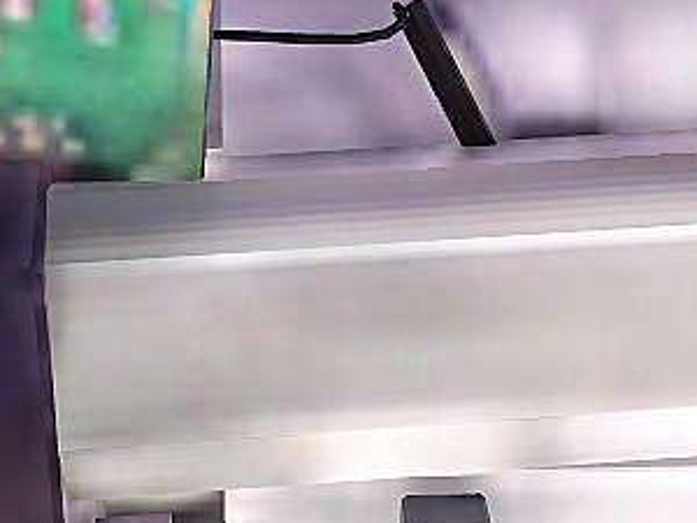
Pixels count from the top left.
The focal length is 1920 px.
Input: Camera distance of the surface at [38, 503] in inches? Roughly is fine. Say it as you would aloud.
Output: Eight inches
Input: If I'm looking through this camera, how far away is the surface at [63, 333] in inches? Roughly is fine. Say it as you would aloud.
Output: Eight inches
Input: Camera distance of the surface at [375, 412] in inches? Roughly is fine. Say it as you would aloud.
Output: Eight inches
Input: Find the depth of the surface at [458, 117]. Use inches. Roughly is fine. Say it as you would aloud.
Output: Nine inches
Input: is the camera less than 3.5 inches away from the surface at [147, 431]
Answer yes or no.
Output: No
